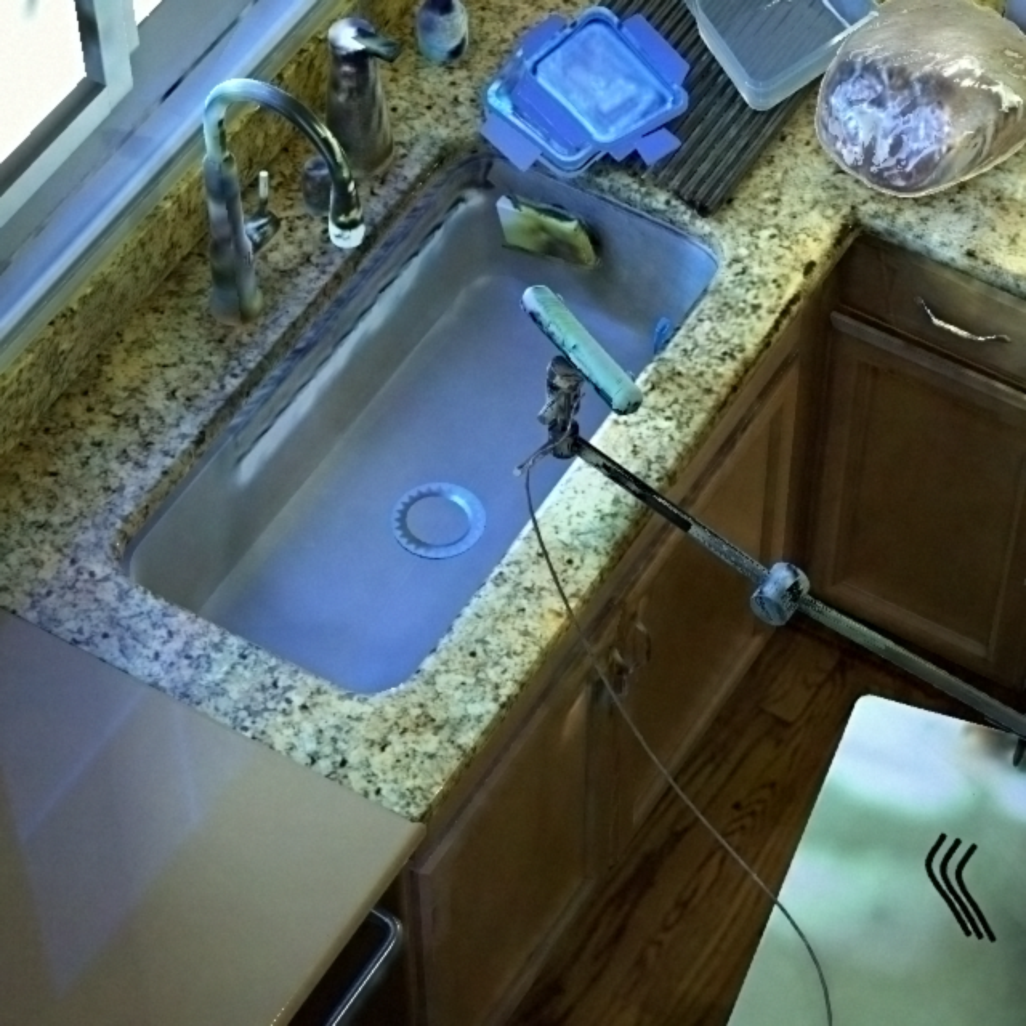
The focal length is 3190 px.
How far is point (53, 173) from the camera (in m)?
3.465
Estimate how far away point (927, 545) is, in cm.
414.1
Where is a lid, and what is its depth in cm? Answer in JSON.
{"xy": [504, 140], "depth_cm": 377.1}
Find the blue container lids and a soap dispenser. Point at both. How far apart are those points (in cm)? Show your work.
Blue container lids: pixel (605, 74), depth ≈ 380.4 cm
Soap dispenser: pixel (355, 39), depth ≈ 362.0 cm
Offset across the image ≈ 29.0 cm
Depth offset = 380.4 − 362.0 = 18.4 cm
Straight-line distance = √(offset across the image² + depth offset²) = √(29.0² + 18.4²) = 34.3 cm
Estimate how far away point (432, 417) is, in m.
3.839
